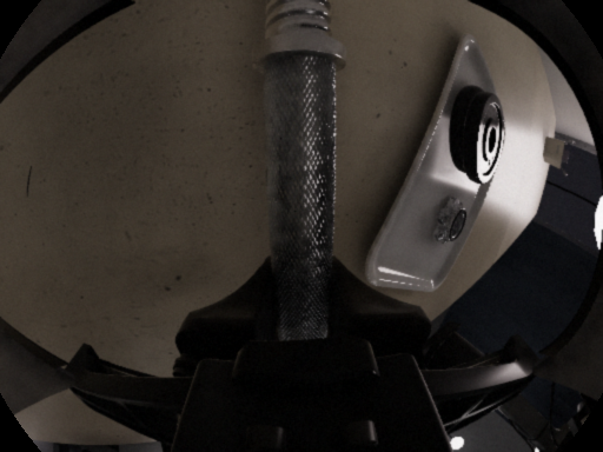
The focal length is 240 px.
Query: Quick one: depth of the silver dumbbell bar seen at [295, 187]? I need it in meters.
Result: 0.076 meters.
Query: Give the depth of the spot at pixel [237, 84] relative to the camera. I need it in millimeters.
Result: 92 millimeters.
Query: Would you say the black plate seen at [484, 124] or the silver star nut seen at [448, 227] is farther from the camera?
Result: The silver star nut.
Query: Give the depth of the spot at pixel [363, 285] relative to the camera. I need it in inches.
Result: 3.4 inches.
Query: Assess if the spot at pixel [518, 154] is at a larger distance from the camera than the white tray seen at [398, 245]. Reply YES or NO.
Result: YES.
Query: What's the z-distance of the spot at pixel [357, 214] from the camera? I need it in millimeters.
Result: 162 millimeters.
